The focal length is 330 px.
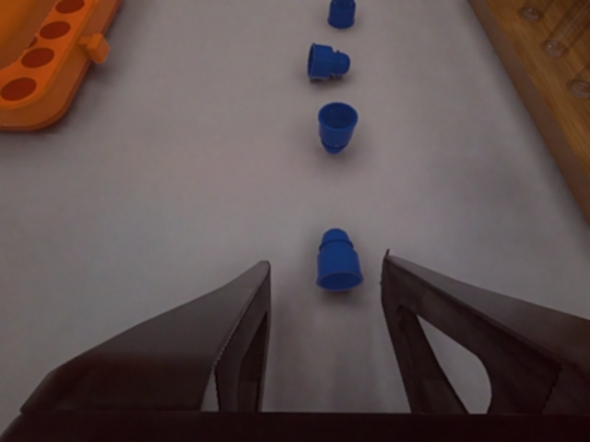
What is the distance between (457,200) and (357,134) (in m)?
0.054

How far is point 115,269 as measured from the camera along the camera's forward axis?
5.02 inches

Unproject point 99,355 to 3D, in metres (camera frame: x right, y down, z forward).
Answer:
(-0.024, 0.016, 0.041)

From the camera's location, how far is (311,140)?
0.157 meters

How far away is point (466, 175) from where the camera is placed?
0.484ft

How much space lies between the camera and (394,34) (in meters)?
0.195

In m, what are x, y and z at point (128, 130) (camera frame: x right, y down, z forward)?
(-0.080, -0.044, 0.161)

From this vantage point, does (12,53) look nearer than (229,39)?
Yes

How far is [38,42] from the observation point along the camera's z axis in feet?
0.564

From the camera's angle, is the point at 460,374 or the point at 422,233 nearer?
the point at 460,374

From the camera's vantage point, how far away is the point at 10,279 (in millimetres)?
126

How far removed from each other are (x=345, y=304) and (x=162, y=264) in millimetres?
71

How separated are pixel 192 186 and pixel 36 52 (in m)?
0.116

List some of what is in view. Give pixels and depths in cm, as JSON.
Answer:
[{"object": "clear test tube", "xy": [560, 35], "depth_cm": 15.9}]

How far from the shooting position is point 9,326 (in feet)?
0.387

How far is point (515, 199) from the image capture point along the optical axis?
0.142 metres

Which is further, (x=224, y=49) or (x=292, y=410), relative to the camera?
(x=224, y=49)

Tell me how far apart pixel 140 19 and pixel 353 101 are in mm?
142
